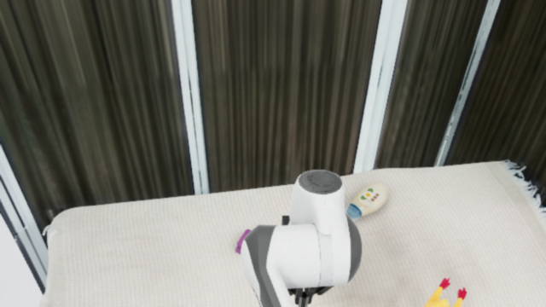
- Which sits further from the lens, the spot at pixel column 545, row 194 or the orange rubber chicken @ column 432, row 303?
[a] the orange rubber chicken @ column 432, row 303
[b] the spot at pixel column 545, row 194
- [b]
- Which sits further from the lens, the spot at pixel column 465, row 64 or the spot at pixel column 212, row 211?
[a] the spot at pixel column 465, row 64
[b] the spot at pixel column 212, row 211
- [a]
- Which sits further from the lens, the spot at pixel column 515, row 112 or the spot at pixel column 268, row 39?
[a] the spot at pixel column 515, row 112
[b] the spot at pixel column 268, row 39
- [a]
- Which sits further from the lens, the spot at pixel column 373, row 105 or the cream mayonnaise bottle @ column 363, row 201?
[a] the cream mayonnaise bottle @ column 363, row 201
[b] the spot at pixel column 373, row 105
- [b]
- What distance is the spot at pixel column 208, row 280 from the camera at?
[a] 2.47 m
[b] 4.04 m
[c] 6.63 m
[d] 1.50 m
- [d]
